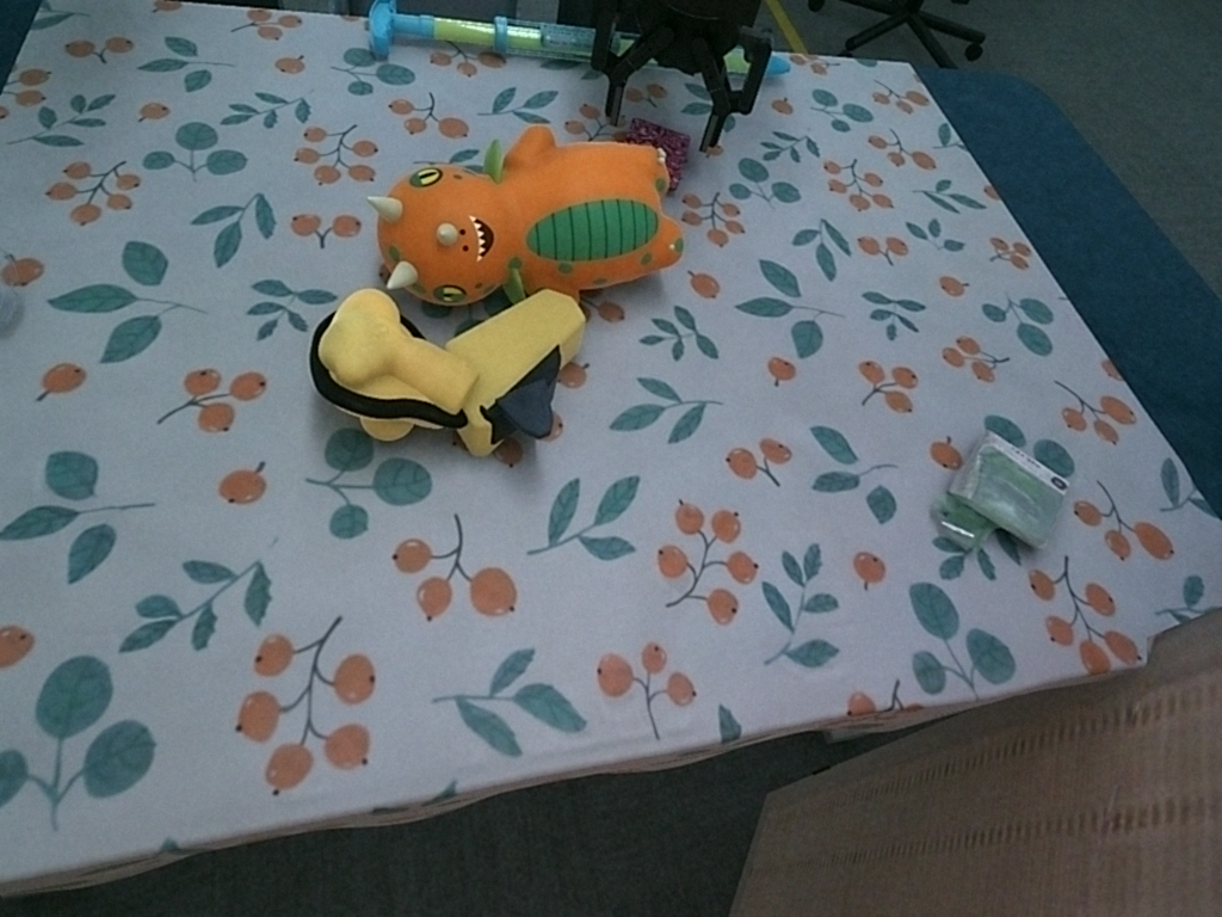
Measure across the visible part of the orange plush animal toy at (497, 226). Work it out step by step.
True size ≈ 20.6 cm
Endpoints: (380, 253), (668, 188)
Apparent size = √((668 - 380)² + (253 - 188)²) = 295 px
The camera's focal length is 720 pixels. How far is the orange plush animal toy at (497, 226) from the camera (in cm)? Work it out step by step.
Distance from the camera = focal length × true size / apparent size = 720 × 20.6 / 295 = 50.3 cm
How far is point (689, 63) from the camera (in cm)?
58.0
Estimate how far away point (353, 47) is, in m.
0.685
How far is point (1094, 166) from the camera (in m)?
0.827
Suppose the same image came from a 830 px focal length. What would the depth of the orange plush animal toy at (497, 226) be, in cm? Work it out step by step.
Distance from the camera = focal length × true size / apparent size = 830 × 20.6 / 295 = 58.0 cm
